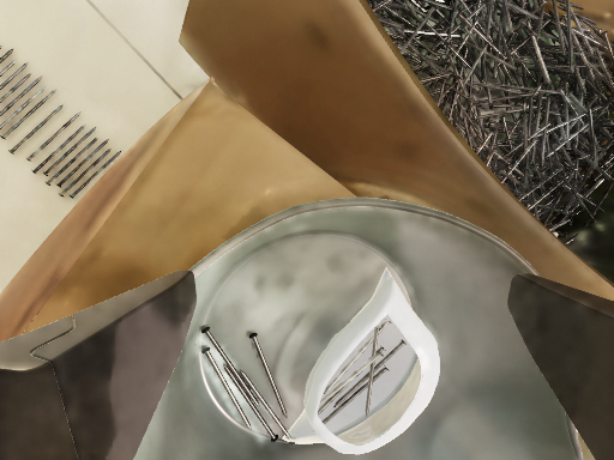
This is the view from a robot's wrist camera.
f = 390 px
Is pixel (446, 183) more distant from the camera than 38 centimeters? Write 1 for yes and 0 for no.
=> 0
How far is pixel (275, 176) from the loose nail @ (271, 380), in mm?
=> About 146 millimeters.
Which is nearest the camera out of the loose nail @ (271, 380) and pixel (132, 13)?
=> The loose nail @ (271, 380).
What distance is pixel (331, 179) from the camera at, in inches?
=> About 10.6 inches.
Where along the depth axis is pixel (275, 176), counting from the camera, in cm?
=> About 26.1 centimeters.
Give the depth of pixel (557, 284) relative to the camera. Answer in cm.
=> About 9.3 centimeters.
